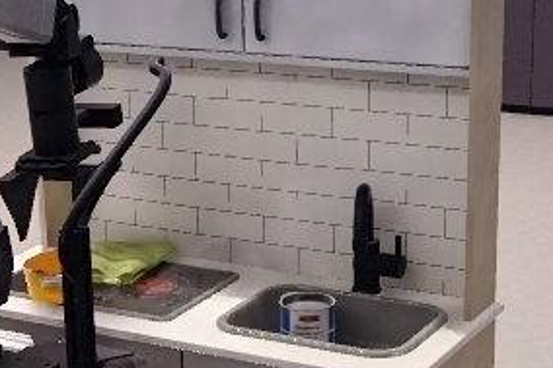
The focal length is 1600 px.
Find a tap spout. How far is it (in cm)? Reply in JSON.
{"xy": [363, 213], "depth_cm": 185.8}
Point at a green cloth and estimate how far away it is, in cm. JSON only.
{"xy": [117, 257], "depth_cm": 211.9}
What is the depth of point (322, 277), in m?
2.042
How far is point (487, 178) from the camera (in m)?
1.842
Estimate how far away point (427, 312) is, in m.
1.903
